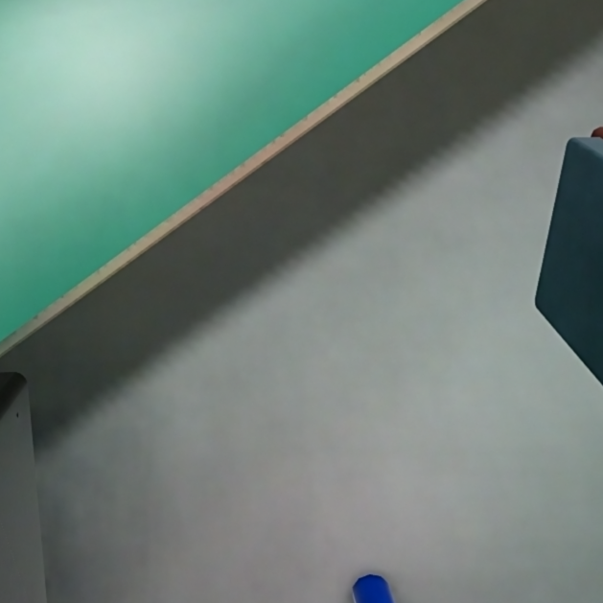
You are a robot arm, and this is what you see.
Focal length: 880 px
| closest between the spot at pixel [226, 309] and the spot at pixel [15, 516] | the spot at pixel [15, 516] |
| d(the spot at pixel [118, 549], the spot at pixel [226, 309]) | 0.304 m |
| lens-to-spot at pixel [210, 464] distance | 0.974 m |
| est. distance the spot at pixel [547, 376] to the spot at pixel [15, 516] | 0.615 m |
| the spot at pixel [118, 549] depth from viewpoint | 0.975 m |
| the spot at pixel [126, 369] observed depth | 0.945 m |
